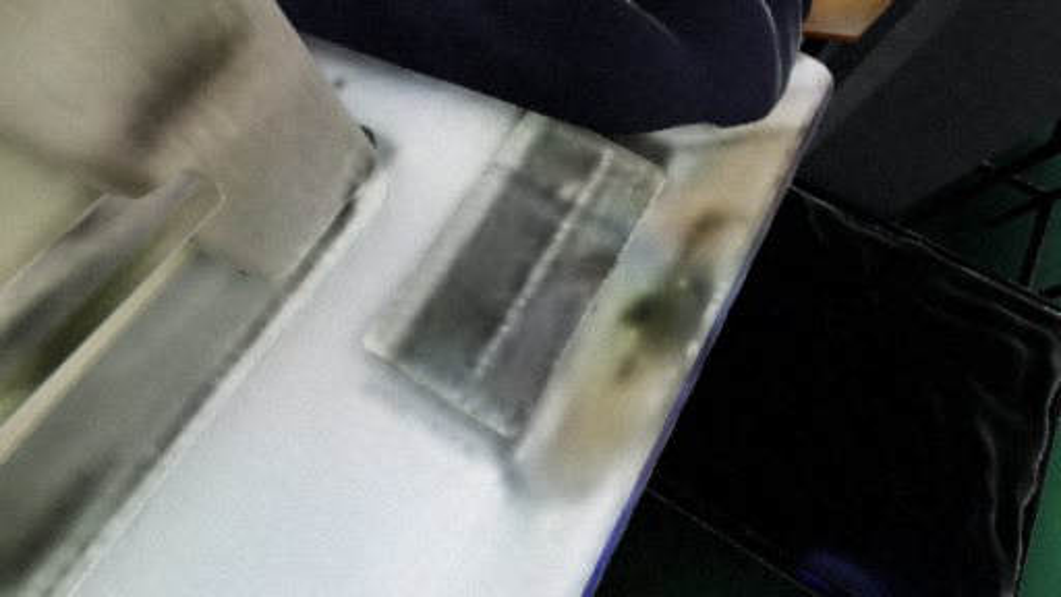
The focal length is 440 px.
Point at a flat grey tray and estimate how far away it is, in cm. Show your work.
Pixel: (548, 241)
Edge pixels: (435, 394), (600, 135)
Size in pixels = √((600 - 435)² + (394 - 135)²) = 307 px
Actual size ≈ 11.2 cm
Distance = focal length × actual size / size in pixels = 440 × 11.2 / 307 = 16.1 cm
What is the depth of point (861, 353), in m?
0.490
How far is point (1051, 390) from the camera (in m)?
0.507
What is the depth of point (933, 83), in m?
0.434
